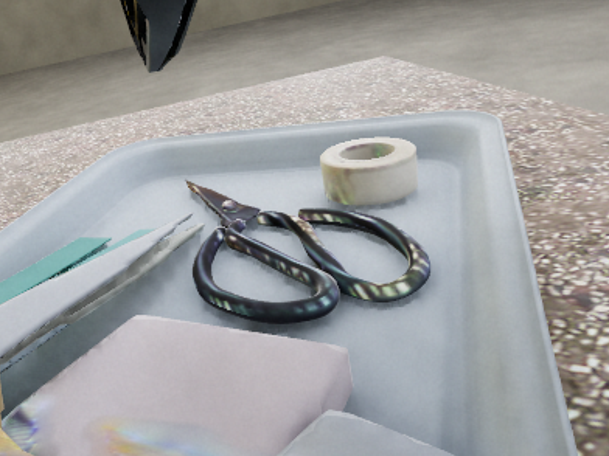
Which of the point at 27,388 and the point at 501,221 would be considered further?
the point at 501,221

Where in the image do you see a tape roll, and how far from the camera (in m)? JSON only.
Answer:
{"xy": [396, 172], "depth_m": 0.277}

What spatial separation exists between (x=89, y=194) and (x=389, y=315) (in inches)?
7.18

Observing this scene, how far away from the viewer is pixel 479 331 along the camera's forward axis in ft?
0.591

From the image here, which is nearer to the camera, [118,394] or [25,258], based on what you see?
[118,394]

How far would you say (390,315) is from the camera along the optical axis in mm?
204

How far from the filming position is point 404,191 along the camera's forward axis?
0.929 ft

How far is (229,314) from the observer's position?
216mm

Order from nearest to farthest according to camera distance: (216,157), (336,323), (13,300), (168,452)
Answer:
(168,452), (13,300), (336,323), (216,157)

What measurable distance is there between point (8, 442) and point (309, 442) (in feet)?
0.203

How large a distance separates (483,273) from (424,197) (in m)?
0.090

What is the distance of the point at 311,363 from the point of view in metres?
0.163

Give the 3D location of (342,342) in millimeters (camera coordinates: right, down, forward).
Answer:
(11, 34, 194)

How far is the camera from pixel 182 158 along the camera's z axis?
0.360 metres

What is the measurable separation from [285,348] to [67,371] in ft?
0.203

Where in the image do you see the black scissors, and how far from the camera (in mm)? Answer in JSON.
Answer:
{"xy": [216, 297], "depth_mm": 214}

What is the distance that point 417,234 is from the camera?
0.253 meters

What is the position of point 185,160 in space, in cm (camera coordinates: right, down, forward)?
(-6.8, -3.9, 35.9)

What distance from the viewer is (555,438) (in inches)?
5.07
